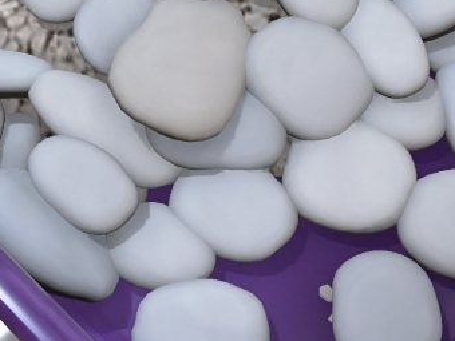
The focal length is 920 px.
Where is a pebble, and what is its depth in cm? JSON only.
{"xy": [371, 174], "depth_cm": 21.9}
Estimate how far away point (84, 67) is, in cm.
23.6
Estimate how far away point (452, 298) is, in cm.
21.8
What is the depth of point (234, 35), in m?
0.226
